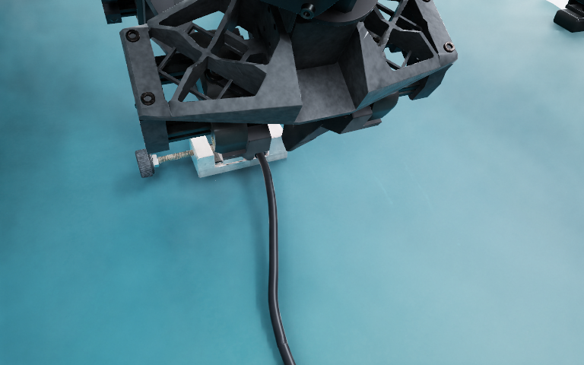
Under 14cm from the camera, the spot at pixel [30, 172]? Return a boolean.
false
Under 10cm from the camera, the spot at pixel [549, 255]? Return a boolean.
false
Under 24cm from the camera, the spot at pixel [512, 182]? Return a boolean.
false
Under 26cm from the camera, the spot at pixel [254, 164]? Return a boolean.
false
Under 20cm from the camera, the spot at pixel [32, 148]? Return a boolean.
false
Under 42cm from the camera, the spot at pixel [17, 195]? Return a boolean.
true
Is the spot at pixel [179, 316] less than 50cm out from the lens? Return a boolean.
true
